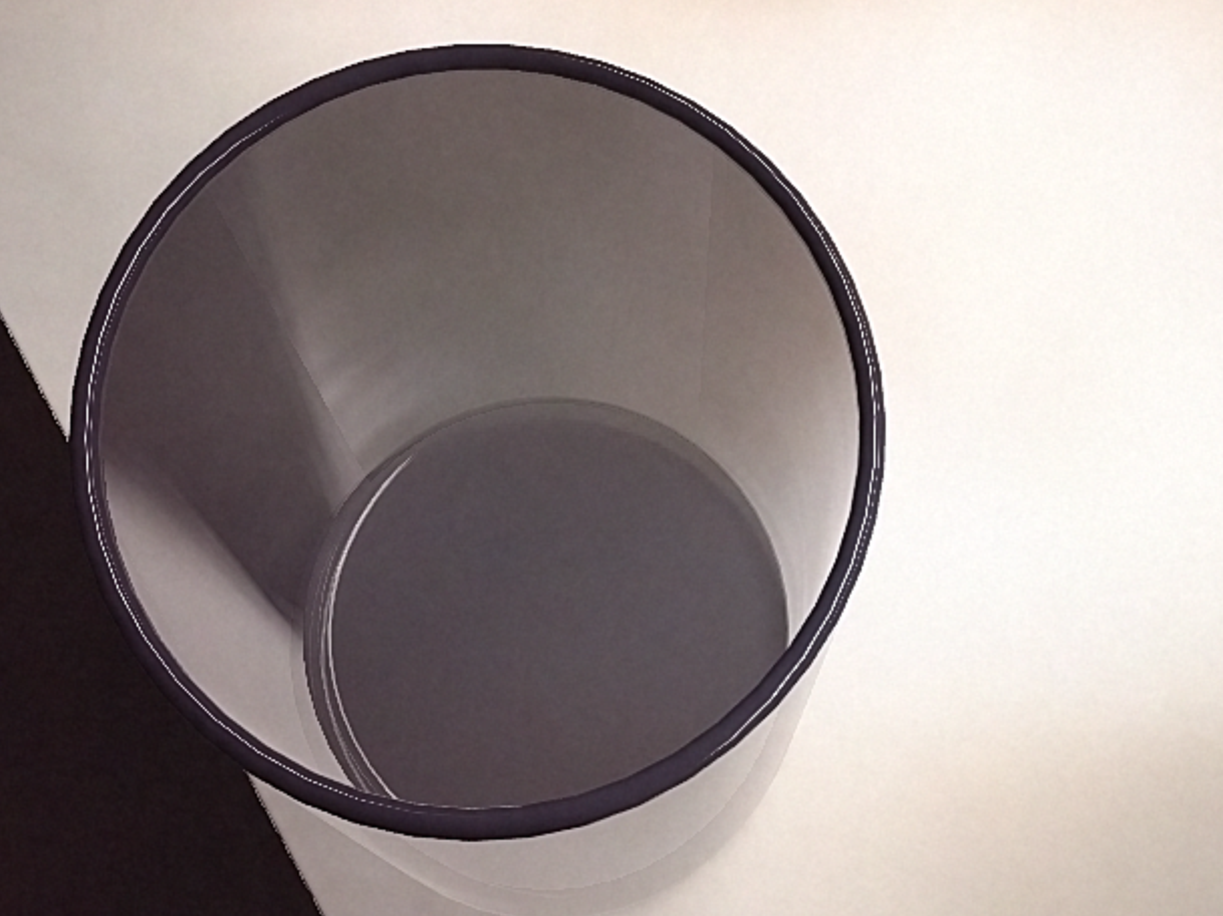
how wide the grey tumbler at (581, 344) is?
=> 75 millimeters.
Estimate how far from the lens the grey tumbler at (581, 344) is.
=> 244 millimeters.
